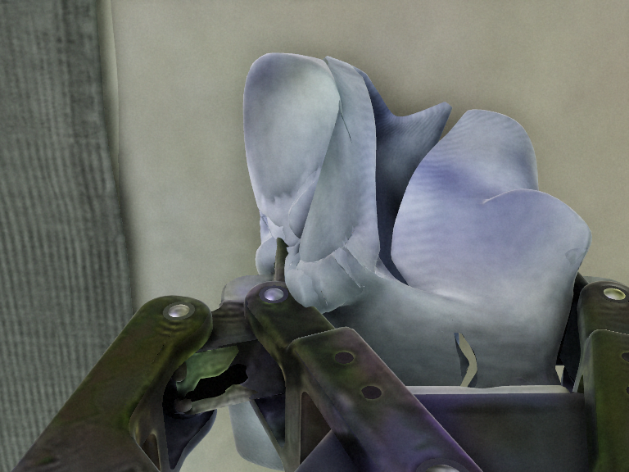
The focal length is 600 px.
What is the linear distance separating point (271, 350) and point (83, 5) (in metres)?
0.126

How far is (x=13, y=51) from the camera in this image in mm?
181

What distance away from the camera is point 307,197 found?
143 millimetres

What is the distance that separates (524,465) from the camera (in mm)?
84

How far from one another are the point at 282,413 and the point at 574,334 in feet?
0.217

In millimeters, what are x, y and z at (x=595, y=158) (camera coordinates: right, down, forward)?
(95, -26, 203)

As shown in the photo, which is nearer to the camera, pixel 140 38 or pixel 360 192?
pixel 360 192

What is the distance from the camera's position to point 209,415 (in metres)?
0.121

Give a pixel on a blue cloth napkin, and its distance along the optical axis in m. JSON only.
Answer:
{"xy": [514, 260], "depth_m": 0.127}

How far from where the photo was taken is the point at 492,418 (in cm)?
9.2

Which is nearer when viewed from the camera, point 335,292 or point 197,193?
point 335,292

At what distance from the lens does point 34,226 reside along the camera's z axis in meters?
0.205

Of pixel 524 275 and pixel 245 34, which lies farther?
pixel 245 34

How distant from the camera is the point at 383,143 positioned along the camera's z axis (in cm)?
16.9

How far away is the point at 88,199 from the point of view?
20.0cm

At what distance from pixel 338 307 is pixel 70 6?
0.405 ft

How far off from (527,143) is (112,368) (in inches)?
4.64

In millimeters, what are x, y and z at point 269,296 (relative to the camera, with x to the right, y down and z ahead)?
(-9, 12, 120)
